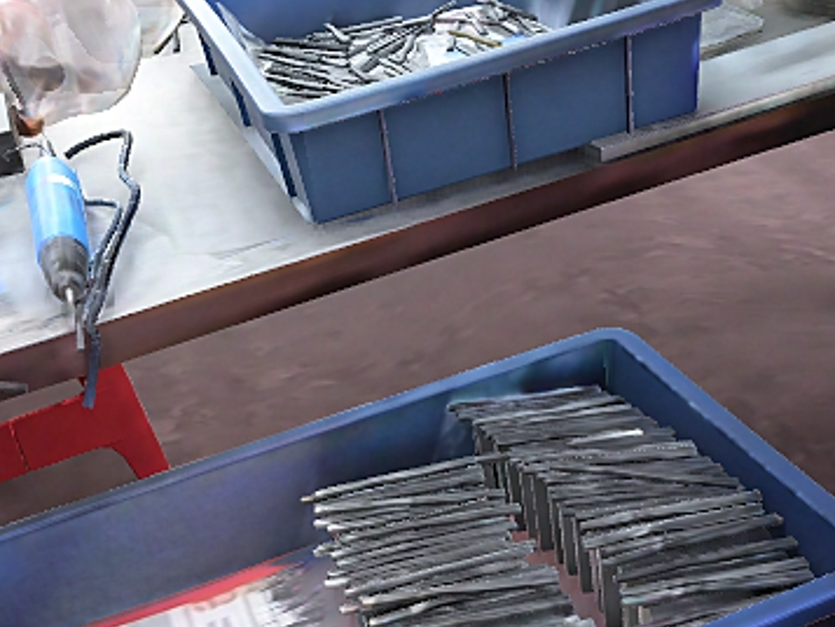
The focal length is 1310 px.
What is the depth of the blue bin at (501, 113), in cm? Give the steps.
True size: about 29.1 cm
Opposite edges: (236, 101), (722, 2)
Size in the image = sqrt((722 - 236)^2 + (101 - 2)^2) = 496 px
Depth = focal length * true size / size in the image = 1310 * 29.1 / 496 = 76.9 cm
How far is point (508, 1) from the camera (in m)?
1.109
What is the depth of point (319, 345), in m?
2.076
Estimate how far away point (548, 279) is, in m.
2.155
